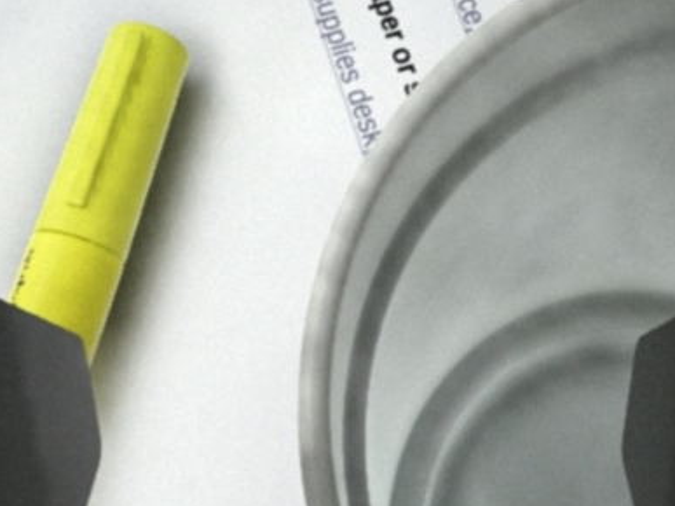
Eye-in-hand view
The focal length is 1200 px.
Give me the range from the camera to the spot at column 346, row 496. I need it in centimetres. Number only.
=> 10.4
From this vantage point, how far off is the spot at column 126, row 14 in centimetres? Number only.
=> 24.1
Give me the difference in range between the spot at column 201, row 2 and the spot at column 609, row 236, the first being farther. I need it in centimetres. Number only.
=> 7.7
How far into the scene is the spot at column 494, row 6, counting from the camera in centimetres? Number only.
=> 23.8
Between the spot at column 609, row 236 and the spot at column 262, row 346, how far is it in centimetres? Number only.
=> 7.5
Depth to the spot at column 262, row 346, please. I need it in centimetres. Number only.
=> 21.6
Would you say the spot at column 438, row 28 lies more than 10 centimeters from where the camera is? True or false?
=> True.
